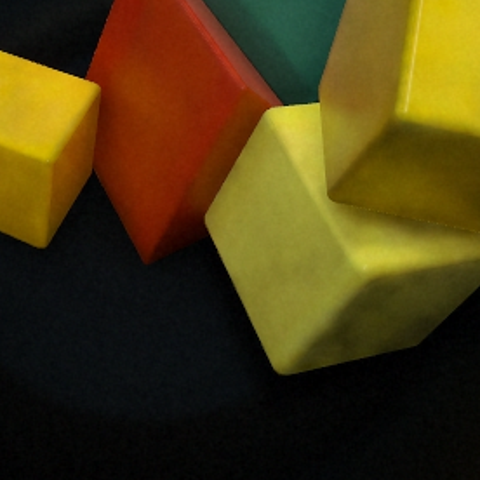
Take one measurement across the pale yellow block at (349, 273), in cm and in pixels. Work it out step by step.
Physical span ≈ 4.2 cm
Endpoints: (222, 184), (432, 331)
Span in the image = sqrt((432 - 222)^2 + (331 - 184)^2) = 256 px
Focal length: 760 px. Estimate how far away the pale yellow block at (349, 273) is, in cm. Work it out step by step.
Distance from the camera = focal length * physical span / span in the image = 760 * 4.2 / 256 = 12.5 cm
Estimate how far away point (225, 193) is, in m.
0.133
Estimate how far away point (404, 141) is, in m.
0.092
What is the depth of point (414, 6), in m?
0.089
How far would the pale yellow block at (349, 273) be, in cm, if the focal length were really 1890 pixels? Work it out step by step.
Distance from the camera = focal length * physical span / span in the image = 1890 * 4.2 / 256 = 31.0 cm
